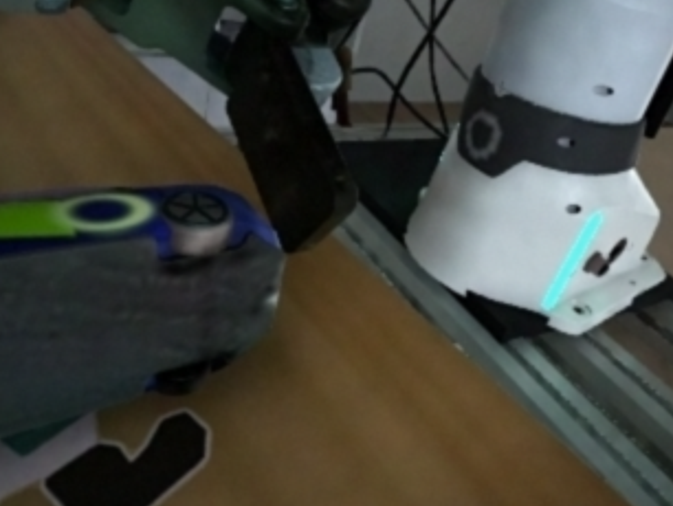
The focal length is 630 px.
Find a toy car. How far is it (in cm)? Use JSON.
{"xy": [23, 322], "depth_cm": 7.9}
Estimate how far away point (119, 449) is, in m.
0.09
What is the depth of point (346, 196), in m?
0.11
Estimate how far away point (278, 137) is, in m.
0.12
